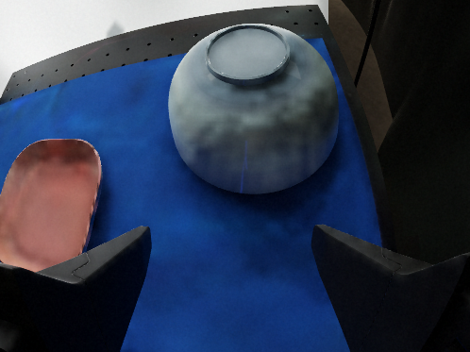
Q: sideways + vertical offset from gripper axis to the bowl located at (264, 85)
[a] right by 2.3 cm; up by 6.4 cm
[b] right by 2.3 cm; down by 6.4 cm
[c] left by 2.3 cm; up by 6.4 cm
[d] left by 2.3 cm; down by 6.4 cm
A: a
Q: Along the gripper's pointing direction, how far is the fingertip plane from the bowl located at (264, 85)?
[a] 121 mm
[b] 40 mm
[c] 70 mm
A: c
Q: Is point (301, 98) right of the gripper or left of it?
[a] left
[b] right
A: b
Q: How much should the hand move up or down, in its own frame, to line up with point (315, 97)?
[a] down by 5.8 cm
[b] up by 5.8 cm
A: b
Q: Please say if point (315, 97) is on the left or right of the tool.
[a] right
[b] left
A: a
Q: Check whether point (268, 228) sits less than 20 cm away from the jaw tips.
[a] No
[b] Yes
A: b
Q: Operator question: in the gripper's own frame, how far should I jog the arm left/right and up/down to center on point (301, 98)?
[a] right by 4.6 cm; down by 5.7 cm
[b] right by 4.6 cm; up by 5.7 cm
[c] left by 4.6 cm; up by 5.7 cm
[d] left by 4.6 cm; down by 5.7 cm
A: b
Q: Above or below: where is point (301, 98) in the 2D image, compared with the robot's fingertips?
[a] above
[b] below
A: a
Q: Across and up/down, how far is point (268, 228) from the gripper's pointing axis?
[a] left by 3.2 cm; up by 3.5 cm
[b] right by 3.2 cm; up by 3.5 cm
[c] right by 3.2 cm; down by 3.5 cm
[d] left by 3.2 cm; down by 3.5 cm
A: c
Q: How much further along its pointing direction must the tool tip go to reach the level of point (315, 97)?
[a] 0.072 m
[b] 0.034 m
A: a
